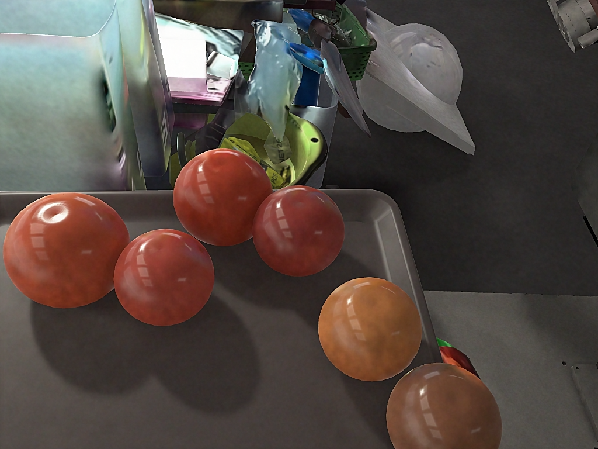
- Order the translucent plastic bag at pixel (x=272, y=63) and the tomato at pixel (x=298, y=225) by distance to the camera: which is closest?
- the tomato
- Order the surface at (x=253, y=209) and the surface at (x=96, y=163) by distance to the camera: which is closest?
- the surface at (x=253, y=209)
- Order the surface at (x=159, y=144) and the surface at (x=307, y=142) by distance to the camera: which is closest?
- the surface at (x=159, y=144)
